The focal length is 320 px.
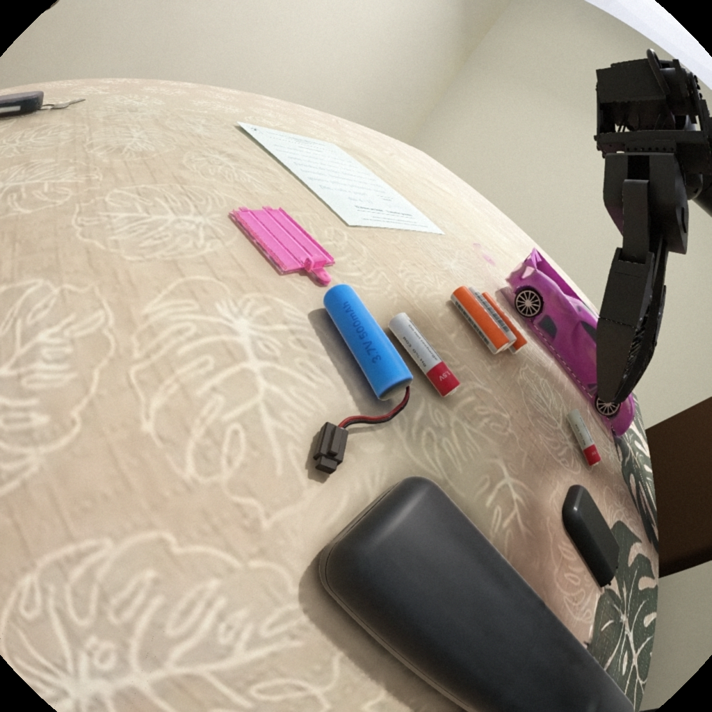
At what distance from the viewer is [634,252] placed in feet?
0.446

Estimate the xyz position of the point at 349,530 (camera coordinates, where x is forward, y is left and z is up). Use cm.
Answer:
(7.3, 0.2, -4.4)

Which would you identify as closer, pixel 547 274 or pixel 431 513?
pixel 431 513

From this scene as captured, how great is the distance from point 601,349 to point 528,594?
0.149m

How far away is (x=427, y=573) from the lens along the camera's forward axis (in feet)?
0.211

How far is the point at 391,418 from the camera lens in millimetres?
114

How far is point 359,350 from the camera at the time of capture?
0.393 ft

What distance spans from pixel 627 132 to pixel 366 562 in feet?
0.989

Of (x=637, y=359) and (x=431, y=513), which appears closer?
(x=431, y=513)

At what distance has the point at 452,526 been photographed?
7.7 centimetres

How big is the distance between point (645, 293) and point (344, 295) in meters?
0.171

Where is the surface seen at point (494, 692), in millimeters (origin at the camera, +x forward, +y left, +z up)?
(46, -37, -91)

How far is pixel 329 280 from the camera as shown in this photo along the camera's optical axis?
15.0 cm

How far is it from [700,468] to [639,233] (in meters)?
0.696

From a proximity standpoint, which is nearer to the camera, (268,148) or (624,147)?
(624,147)

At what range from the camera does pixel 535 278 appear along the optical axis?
0.844 ft

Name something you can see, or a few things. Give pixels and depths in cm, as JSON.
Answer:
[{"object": "white paper sheet", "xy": [322, 158], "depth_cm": 30.1}, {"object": "pink plastic slab", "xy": [291, 240], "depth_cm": 16.0}, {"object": "blue battery pack", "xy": [349, 308], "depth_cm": 12.5}, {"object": "purple toy car", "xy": [573, 327], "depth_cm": 24.7}, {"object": "dark grey remote", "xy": [547, 663], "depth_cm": 5.3}, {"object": "black battery cover", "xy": [592, 530], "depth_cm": 12.2}]

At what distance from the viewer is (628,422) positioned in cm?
22.8
